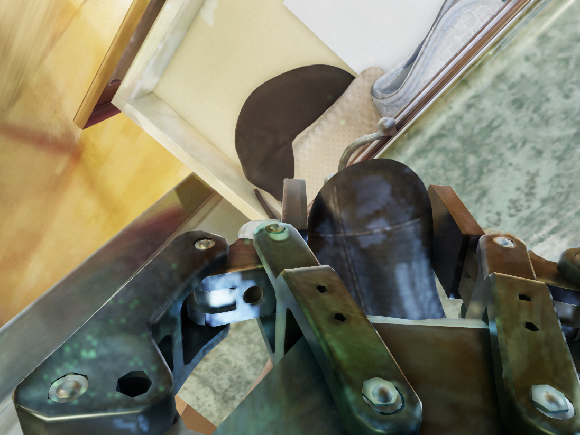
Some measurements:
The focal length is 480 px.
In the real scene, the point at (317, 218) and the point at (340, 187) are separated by 15 millimeters, point to point.
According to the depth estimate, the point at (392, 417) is 67 millimeters from the camera.
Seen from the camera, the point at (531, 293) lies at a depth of 96 millimeters.
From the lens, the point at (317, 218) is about 164 millimeters away.
